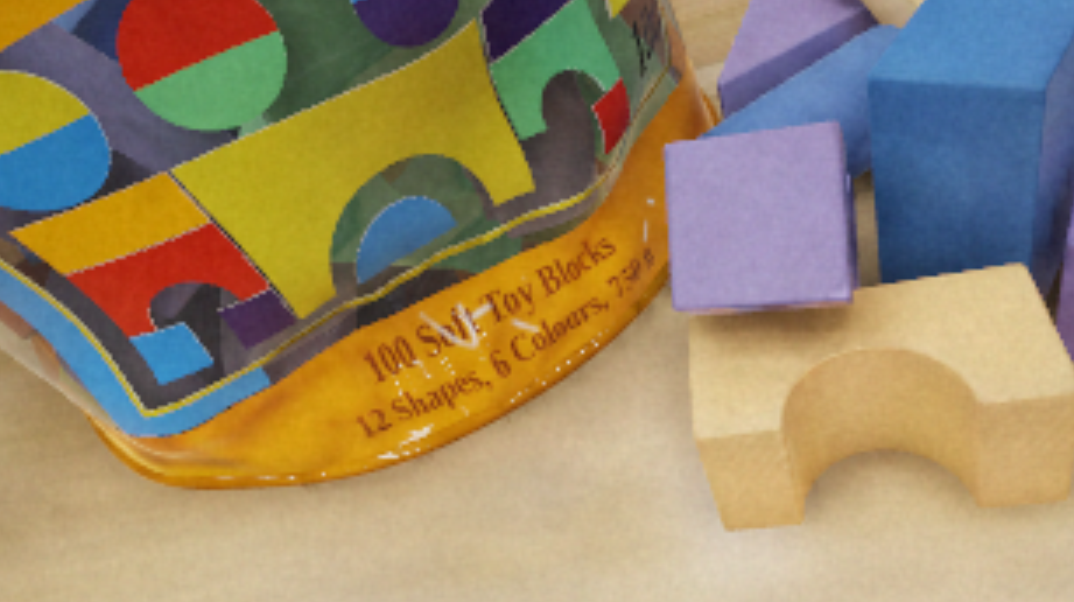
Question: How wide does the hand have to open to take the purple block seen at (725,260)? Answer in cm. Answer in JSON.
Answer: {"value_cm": 4.2}

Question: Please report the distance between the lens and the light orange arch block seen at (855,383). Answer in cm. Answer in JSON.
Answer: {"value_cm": 18.8}

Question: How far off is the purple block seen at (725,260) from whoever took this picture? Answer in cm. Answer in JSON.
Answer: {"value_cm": 17.7}

